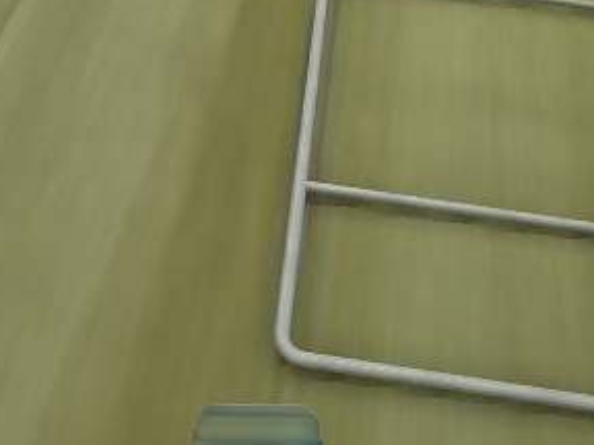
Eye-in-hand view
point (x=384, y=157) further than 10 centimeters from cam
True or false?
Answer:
true
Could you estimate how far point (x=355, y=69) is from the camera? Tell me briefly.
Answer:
Approximately 31.5 centimeters.
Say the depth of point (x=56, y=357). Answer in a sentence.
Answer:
Its depth is about 22.1 centimeters.
